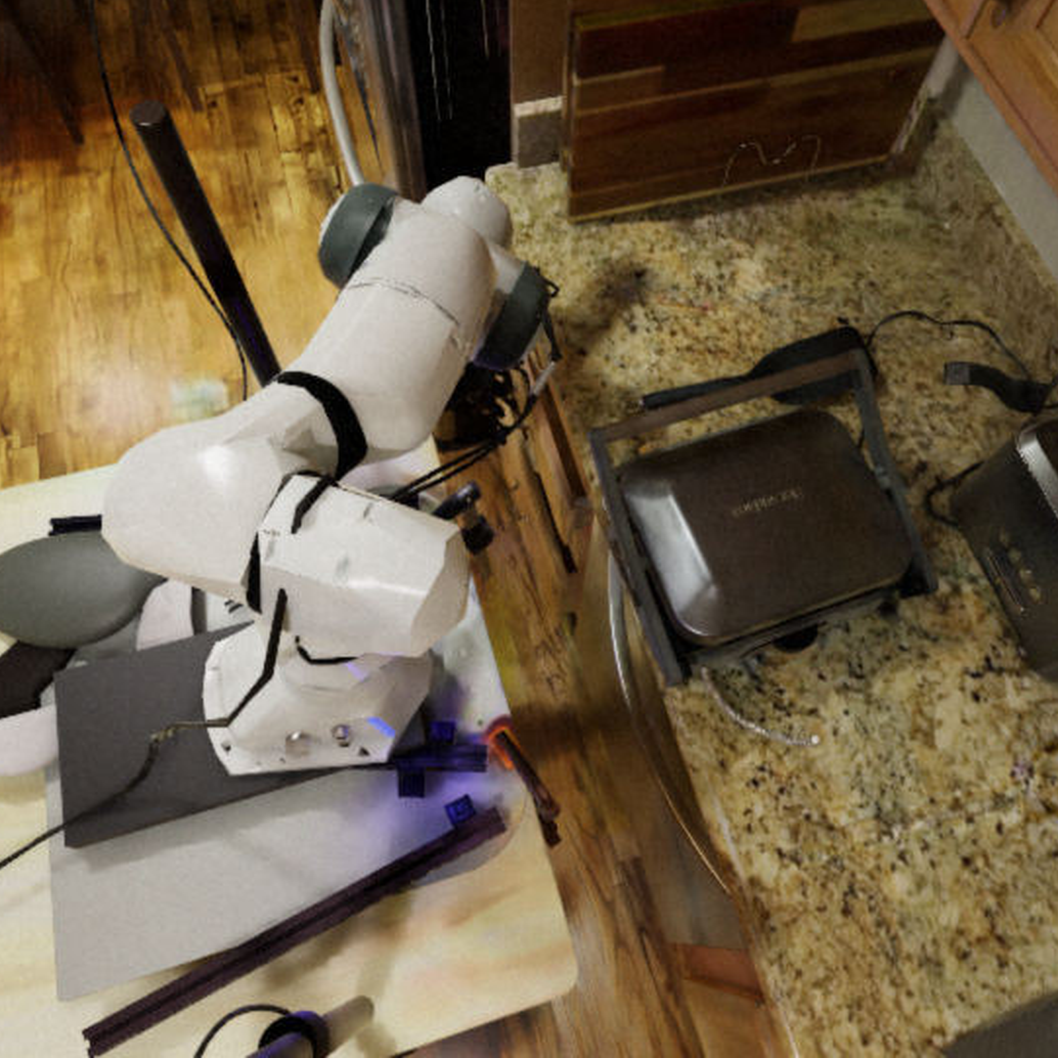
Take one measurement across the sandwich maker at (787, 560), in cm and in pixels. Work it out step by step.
True size ≈ 33.2 cm
Opposite edges: (634, 609), (912, 521)
Size in pixels = √((912 − 634)² + (609 − 521)²) = 292 px
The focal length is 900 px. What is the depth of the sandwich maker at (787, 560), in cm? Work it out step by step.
Depth = focal length × true size ÷ size in pixels = 900 × 33.2 ÷ 292 = 102.3 cm
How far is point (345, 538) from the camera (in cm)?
56.3
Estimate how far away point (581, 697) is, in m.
1.915
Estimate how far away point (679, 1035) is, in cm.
165.4
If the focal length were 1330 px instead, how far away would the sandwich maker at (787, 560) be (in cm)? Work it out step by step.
Depth = focal length × true size ÷ size in pixels = 1330 × 33.2 ÷ 292 = 151.2 cm
